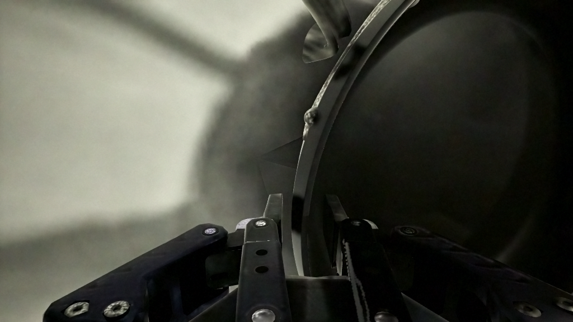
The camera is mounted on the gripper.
| point (376, 14)-point (413, 186) closer to camera | point (376, 14) |
| lens-to-point (428, 109) distance (cm) | 20.5 |
| camera range to point (52, 211) (cm) | 16.8 |
| point (428, 109) ↔ point (146, 274) distance (cm) | 18.6 |
